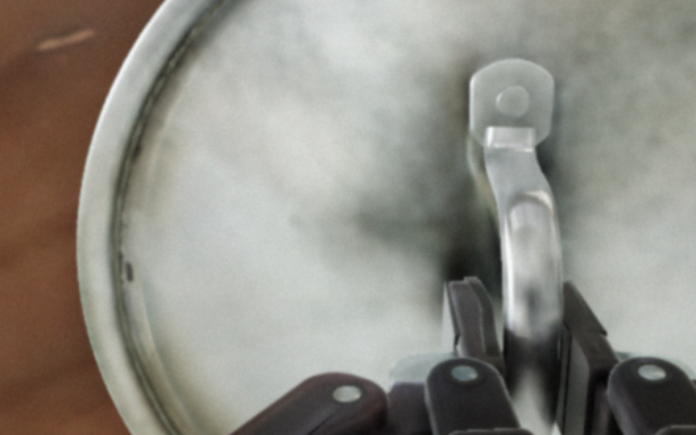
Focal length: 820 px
> I need the actual distance from the point at <404, 347> to the point at <305, 339>, not the on-screen one.
1) 4.8 cm
2) 10.1 cm
3) 2.3 cm
3
> Please report the distance between the lens and the point at <305, 339>.
1) 9.9 cm
2) 19.2 cm
2
> Could you estimate how far the point at <326, 153> is from the camera?
1) 8.9 cm
2) 17.9 cm
2
> Tell me the distance between the camera and the point at <193, 115>.
1) 18.1 cm
2) 37.0 cm
1
> If I'm looking through this camera, how far away is the point at <132, 119>?
1) 8.7 cm
2) 4.2 cm
3) 2.1 cm
4) 18.0 cm
4
